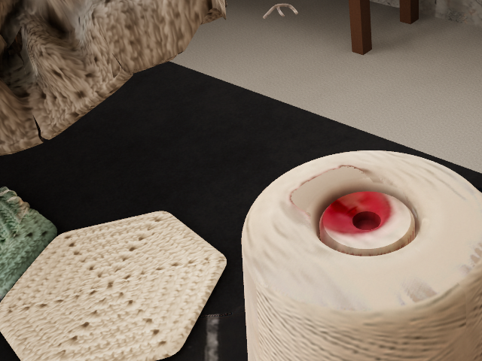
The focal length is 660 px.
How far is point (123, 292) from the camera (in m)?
0.47
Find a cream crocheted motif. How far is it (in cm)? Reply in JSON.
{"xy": [148, 258], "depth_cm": 49.4}
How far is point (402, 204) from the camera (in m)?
0.26
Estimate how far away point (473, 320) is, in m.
0.23
